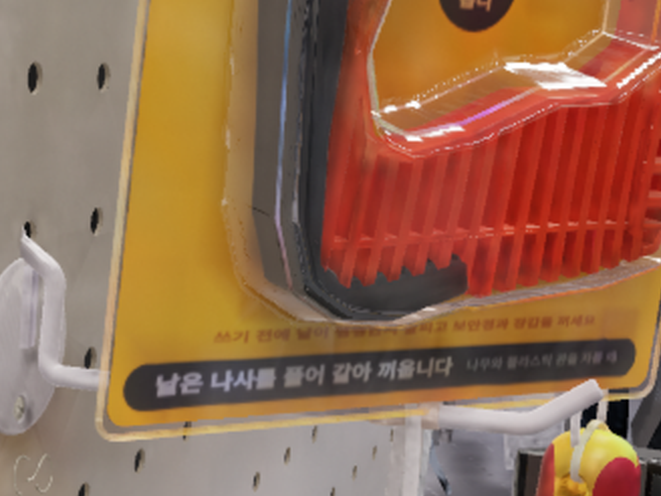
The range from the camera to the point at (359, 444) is 0.526 meters.
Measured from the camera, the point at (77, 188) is 0.275 meters away.
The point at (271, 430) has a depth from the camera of 0.416 meters.
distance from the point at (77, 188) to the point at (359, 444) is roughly 0.271 meters
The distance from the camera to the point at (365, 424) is 0.532 meters.
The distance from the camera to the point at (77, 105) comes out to 0.271 meters.
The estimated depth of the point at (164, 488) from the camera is 0.338 meters.
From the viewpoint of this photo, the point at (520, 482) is 0.443 meters away.
